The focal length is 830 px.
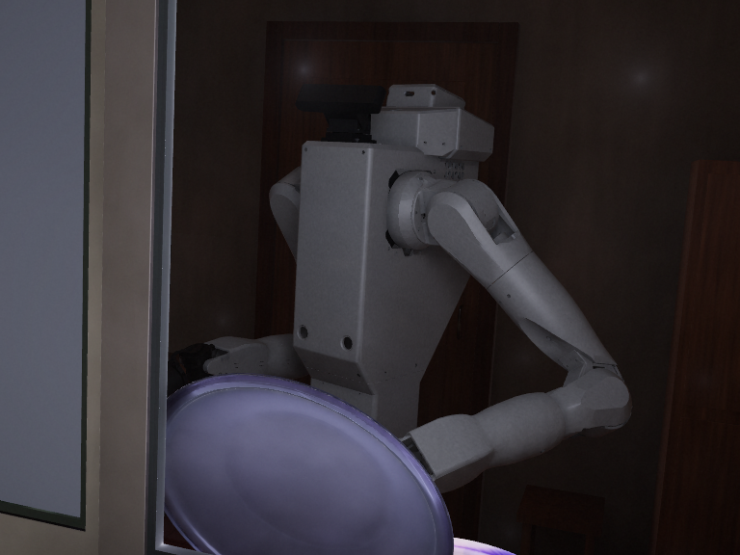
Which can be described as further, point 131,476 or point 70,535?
point 70,535

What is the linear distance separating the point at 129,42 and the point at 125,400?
0.279 m

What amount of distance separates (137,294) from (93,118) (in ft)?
0.487

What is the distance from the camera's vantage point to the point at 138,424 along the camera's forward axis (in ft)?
2.180

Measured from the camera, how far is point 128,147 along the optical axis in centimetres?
63.8

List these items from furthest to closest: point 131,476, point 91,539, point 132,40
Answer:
point 91,539 → point 131,476 → point 132,40

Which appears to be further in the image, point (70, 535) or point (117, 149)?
point (70, 535)

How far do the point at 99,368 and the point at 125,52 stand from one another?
0.260m

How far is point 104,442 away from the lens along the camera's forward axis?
2.219 ft

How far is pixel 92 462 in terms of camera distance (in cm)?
71.0

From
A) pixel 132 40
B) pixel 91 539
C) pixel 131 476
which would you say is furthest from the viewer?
pixel 91 539

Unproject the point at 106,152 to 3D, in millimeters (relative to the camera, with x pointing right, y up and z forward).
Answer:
(-205, 97, 645)

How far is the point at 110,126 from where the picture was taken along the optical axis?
0.641 metres

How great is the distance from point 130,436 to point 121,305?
10.6 centimetres

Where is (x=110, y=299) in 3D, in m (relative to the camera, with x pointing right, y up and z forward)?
(-0.207, -0.017, 0.659)

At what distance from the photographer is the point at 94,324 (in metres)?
0.692

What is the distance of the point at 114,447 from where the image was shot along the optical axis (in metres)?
0.674

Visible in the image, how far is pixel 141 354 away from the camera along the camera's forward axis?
2.153 feet

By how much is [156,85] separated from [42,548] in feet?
1.384

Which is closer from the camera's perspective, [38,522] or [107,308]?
[107,308]

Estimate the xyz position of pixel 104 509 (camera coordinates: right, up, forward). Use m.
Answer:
(-0.219, -0.191, 0.684)

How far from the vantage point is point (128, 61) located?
63.0 cm

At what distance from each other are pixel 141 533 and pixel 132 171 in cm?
29.2
